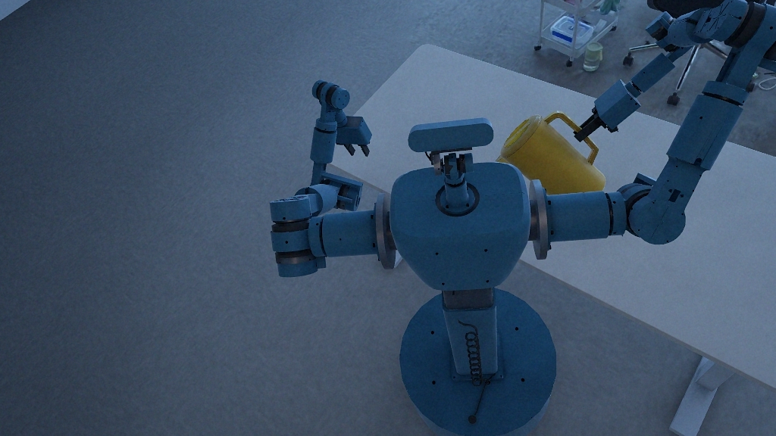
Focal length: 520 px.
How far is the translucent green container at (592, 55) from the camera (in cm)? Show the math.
True size ≈ 15.8 cm
Opposite edges: (592, 71), (593, 41)
Size in the image = √((593 - 592)² + (71 - 41)²) = 30 px
Distance from the camera = focal length · true size / size in the image = 520 · 15.8 / 30 = 273.9 cm
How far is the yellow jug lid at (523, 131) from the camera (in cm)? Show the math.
True size ≈ 14.6 cm
Opposite edges: (500, 155), (540, 115)
Size in the image = √((540 - 500)² + (155 - 115)²) = 57 px
Distance from the camera = focal length · true size / size in the image = 520 · 14.6 / 57 = 133.2 cm
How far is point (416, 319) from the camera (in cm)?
200.2
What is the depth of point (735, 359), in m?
1.297
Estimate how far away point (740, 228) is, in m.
1.481
